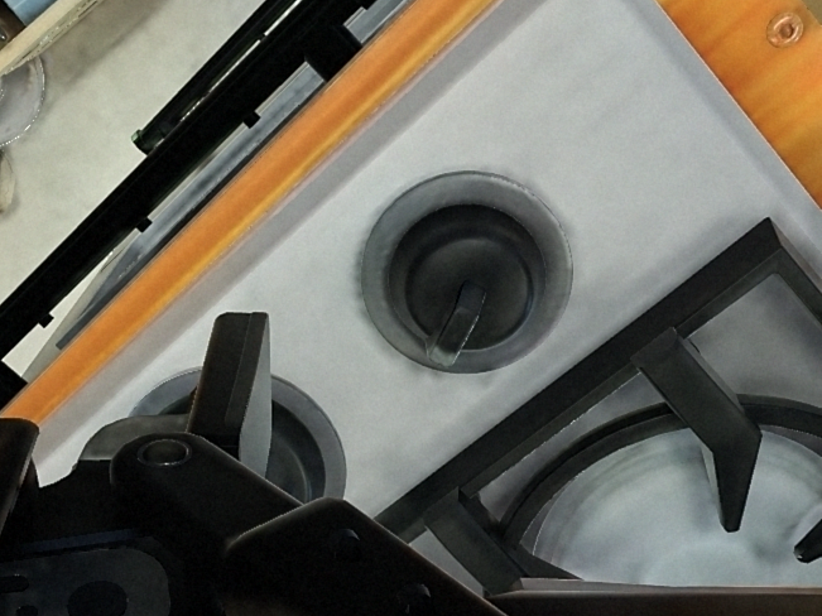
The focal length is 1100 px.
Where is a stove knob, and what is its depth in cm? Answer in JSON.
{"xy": [456, 250], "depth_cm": 24.4}
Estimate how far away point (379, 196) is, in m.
0.255
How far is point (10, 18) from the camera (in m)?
0.714
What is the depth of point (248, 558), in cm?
9.6
